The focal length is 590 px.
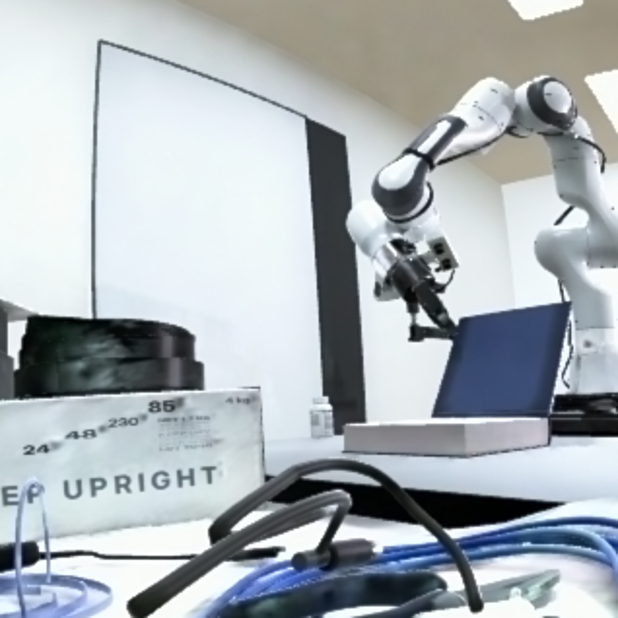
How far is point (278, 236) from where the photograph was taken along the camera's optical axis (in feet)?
9.064

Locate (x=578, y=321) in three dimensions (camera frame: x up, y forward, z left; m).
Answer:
(-0.002, 1.220, -0.586)

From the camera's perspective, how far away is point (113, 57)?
2.219 m

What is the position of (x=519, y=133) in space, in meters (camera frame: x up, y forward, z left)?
(0.417, 1.268, -0.469)

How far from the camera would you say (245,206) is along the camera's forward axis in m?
2.632

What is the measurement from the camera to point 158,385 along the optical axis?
0.537 metres

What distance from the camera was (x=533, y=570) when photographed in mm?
270

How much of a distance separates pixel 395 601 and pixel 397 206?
3.032 ft

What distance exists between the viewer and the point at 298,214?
2.895 m

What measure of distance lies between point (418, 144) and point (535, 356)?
1.520 feet

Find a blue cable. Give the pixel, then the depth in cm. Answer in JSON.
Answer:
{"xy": [527, 533], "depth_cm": 30.1}

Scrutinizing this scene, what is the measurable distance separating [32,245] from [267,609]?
1905 mm

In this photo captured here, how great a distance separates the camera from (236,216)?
257.6cm

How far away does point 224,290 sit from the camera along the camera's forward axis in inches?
96.56
